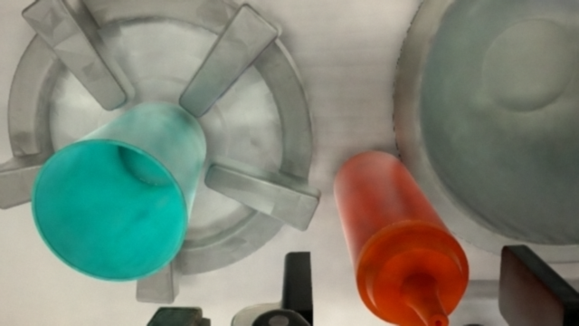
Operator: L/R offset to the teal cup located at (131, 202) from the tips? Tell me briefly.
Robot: Around 9.7 cm to the left.
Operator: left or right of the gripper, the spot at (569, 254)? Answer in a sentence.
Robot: The answer is right.
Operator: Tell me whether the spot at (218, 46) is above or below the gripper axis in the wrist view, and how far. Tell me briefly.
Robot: Estimate: 6.5 cm up.
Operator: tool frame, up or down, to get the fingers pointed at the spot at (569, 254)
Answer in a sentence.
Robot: Go down.
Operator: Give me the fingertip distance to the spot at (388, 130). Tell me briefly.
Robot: approx 9.0 cm
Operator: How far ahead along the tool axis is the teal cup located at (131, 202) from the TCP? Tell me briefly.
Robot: Roughly 5.4 cm ahead of the tips.
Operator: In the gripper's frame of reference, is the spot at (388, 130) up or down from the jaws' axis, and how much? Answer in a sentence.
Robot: Go 2.7 cm up.
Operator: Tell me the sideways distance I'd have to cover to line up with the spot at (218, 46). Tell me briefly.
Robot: 6.1 cm to the left, more or less.
